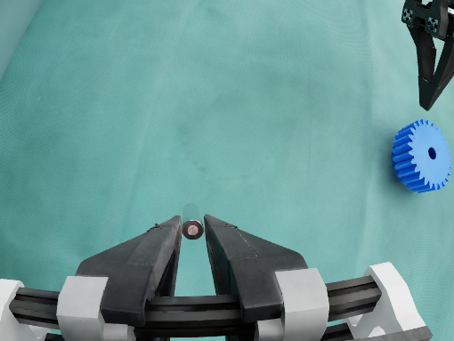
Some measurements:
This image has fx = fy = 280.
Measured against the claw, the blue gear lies right.
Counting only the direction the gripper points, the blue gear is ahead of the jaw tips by 7.2 cm.
